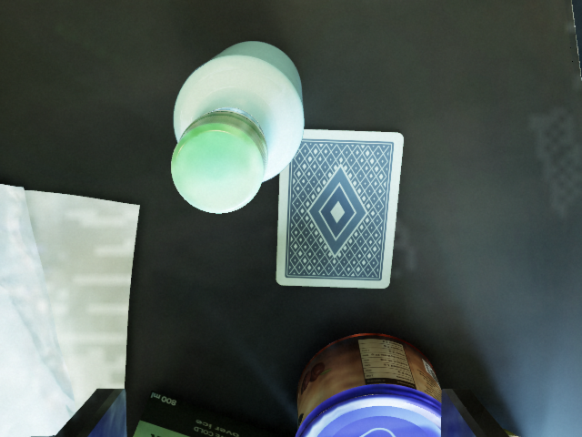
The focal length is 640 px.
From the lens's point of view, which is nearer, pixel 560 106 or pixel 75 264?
pixel 560 106

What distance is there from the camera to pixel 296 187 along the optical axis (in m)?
0.341

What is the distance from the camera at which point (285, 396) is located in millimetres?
384

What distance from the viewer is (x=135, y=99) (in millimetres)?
328

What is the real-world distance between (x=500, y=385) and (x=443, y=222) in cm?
11.0

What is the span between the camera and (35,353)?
372mm

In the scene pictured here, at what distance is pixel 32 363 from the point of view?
374 mm

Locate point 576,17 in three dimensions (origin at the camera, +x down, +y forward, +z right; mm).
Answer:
(-184, 590, 261)

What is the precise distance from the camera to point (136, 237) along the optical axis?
1.156ft

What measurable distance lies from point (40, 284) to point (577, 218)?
11.70 inches

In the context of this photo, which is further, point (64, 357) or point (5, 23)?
point (64, 357)

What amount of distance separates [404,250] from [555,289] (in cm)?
8.9

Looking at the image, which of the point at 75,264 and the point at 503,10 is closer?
the point at 503,10

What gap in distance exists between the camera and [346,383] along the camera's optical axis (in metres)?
0.328

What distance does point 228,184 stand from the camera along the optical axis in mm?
170

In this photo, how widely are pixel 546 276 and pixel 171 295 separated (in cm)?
21.0

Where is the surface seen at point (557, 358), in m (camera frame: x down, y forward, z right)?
(0.081, 0.375, 0.155)
